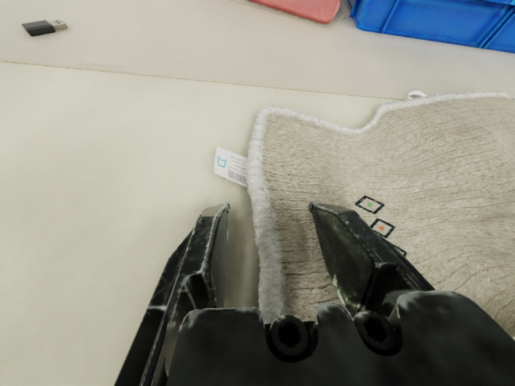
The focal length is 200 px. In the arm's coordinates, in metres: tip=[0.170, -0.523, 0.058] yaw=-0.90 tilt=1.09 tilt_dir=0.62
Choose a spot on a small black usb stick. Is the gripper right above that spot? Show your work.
Small black usb stick: pixel (45, 28)
Spot straight below the gripper: (267, 214)
Offset right in the picture ≈ -0.216 m
Offset up in the picture ≈ 0.222 m
Picture right, in the arm's axes = (cos(yaw), sin(yaw)) = (cos(-0.90), sin(-0.90)) = (0.622, -0.783)
Picture up, in the arm's axes = (-sin(yaw), cos(yaw)) = (0.783, 0.622)
Move = offset right × picture right + offset up × picture up = -0.216 × (0.622, -0.783) + 0.222 × (0.783, 0.622) = (0.039, 0.307) m
Target = tip + move = (0.170, -0.523) + (0.039, 0.307) = (0.209, -0.216) m
Length of the move = √(0.039² + 0.307²) = 0.309 m
Lined up (within 0.02 m)? 0.309 ≥ 0.02, so no
